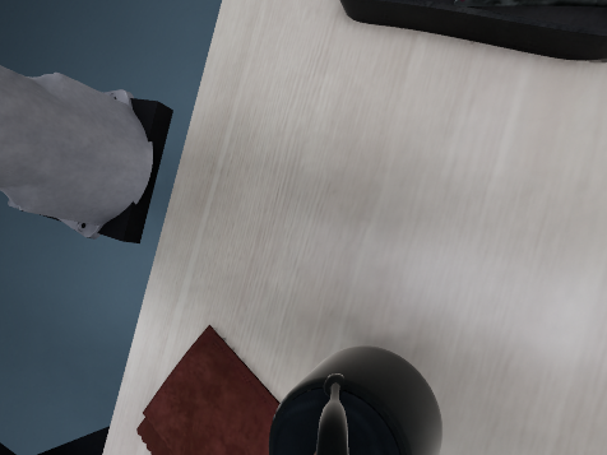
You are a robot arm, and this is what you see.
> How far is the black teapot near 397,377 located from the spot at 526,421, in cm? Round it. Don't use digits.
fifteen centimetres
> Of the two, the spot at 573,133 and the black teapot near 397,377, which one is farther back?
the spot at 573,133
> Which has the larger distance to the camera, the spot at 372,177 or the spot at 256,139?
the spot at 256,139
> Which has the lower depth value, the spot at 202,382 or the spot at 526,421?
the spot at 526,421
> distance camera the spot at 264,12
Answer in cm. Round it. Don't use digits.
forty-two centimetres
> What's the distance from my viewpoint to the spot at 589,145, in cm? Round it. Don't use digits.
twenty-six centimetres
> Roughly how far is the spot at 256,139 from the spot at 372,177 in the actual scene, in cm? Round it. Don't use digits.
fourteen centimetres
